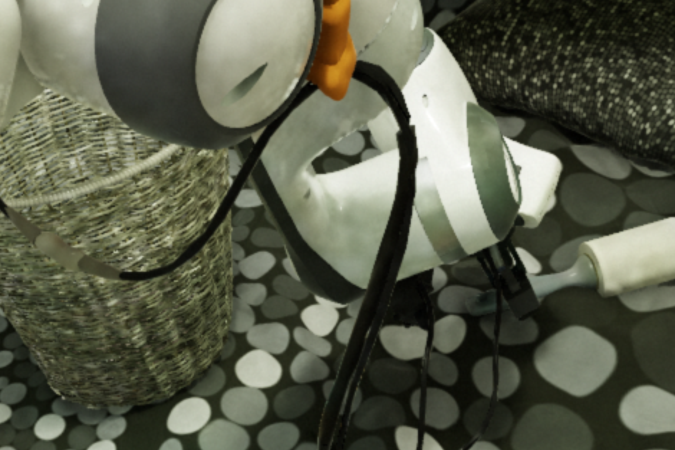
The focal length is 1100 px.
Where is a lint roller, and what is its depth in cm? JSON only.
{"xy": [645, 252], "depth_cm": 109.4}
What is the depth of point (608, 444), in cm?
98.7
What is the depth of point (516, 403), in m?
1.03
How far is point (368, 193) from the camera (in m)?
0.80
